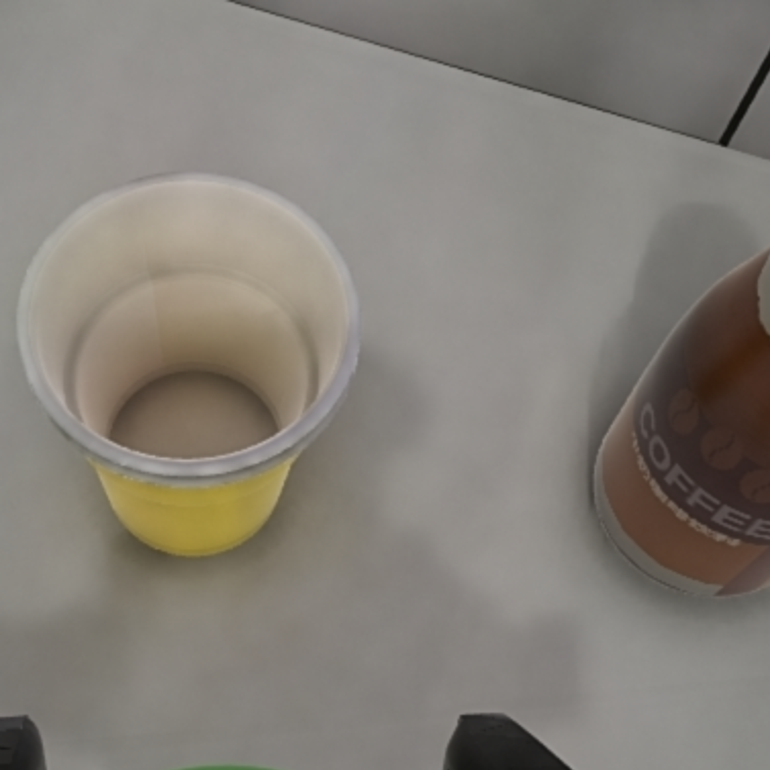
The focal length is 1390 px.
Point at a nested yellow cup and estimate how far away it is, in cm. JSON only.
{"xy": [152, 276], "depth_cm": 33.6}
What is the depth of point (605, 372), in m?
0.391
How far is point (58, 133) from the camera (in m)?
0.424
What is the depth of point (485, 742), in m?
0.102
